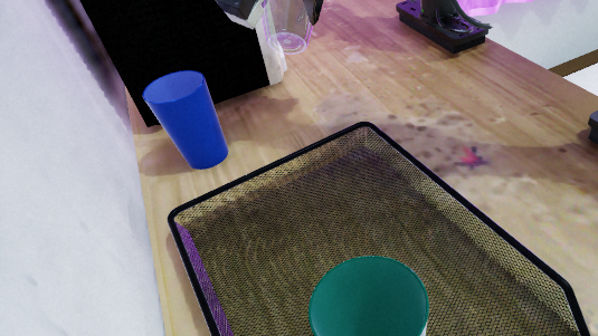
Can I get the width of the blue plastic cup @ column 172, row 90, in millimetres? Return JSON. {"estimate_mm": 68}
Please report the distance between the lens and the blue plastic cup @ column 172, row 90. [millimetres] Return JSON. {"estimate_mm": 538}
